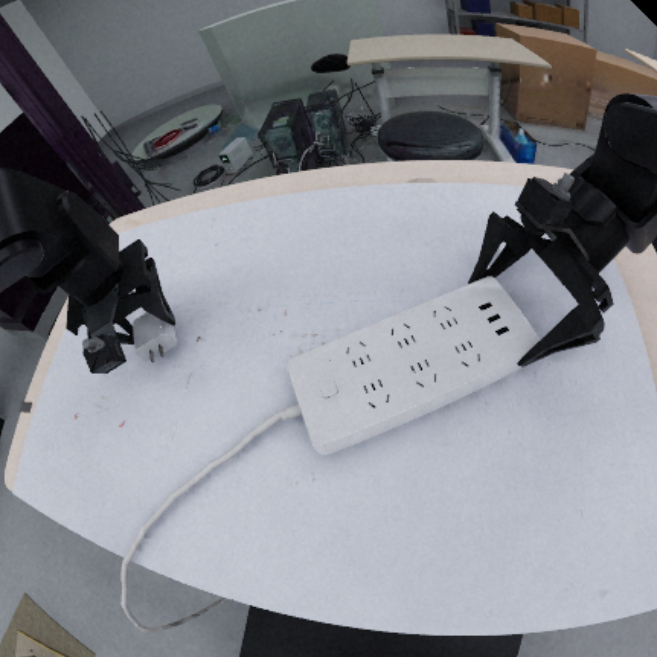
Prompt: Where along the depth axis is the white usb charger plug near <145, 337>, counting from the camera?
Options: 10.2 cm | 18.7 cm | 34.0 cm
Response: 34.0 cm

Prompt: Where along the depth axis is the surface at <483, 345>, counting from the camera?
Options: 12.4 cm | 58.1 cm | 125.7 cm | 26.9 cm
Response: 26.9 cm

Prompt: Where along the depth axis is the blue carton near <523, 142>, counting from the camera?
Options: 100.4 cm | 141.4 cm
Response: 141.4 cm

